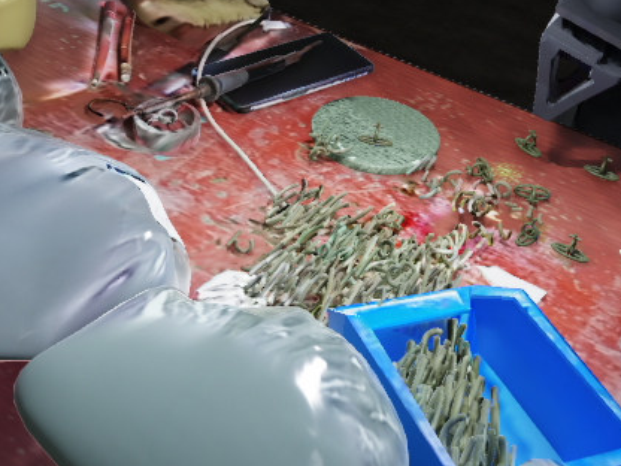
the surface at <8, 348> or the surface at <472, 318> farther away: The surface at <472, 318>.
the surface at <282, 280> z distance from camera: 27.5 inches.
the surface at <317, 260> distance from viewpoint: 28.2 inches.
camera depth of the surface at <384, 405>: 20.5 inches.
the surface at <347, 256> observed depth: 29.3 inches.
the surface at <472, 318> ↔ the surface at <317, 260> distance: 4.4 inches.
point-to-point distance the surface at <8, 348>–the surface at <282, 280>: 8.5 inches.
